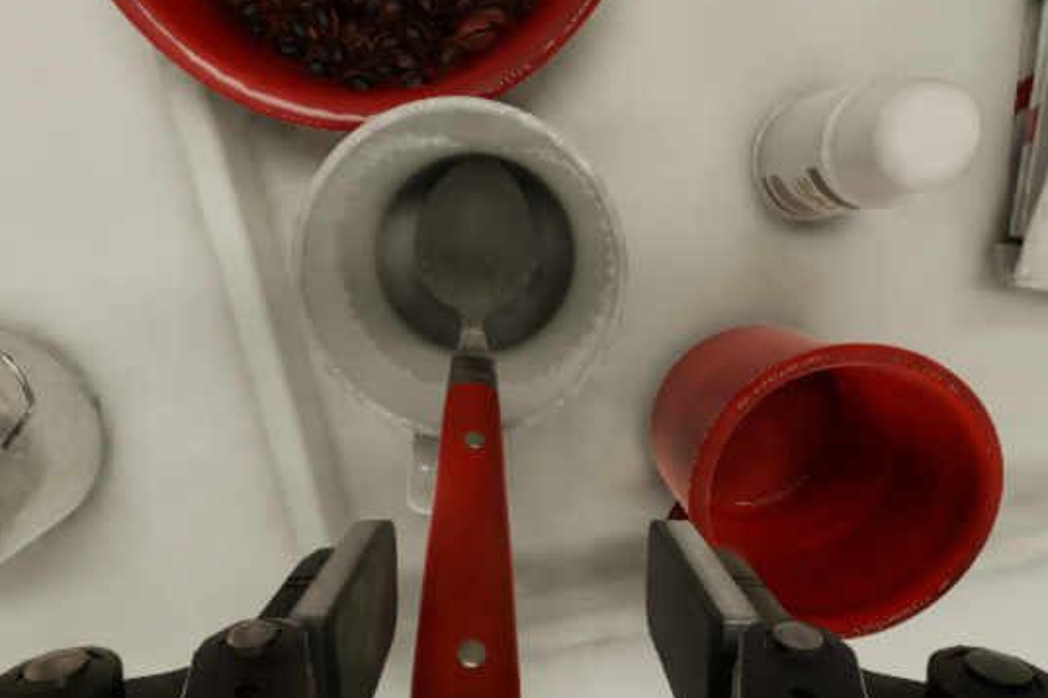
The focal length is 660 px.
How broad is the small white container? roughly 37 millimeters
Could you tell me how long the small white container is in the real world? roughly 77 millimeters
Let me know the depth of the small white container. roughly 174 millimeters
